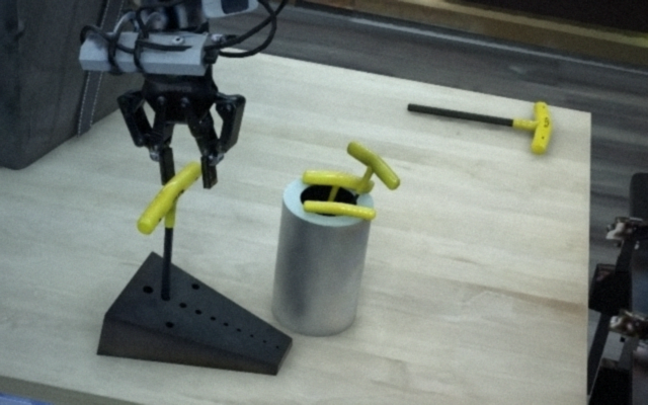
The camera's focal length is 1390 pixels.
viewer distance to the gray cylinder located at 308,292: 5ft
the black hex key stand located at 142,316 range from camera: 5ft
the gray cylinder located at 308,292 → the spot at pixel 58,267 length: 1ft
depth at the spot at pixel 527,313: 5ft
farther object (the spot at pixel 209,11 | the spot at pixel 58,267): the spot at pixel 58,267
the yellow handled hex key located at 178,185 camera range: 5ft
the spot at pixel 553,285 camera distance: 6ft
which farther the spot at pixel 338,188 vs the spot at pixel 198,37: the spot at pixel 338,188
